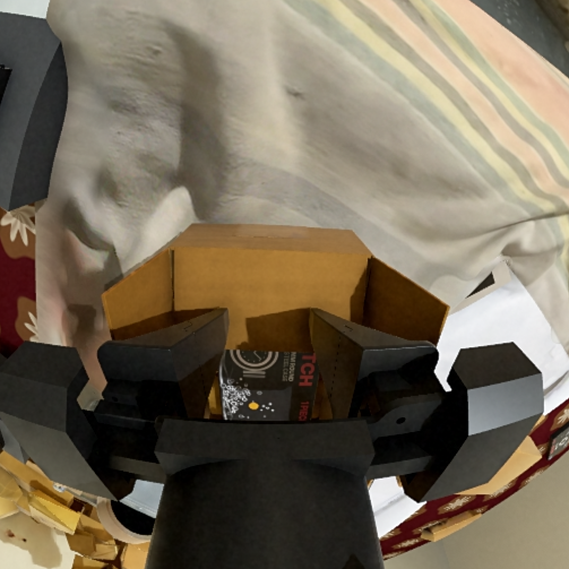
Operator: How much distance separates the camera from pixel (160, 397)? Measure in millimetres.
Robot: Approx. 87 millimetres.
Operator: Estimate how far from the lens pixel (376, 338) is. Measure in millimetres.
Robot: Approx. 99 millimetres.
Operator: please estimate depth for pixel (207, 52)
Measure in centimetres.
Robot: Approx. 12 centimetres.
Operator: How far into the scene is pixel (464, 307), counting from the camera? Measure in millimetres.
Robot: Approx. 296 millimetres.
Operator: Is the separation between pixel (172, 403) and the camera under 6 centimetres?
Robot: No.
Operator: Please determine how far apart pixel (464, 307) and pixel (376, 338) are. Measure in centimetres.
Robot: Approx. 26 centimetres.
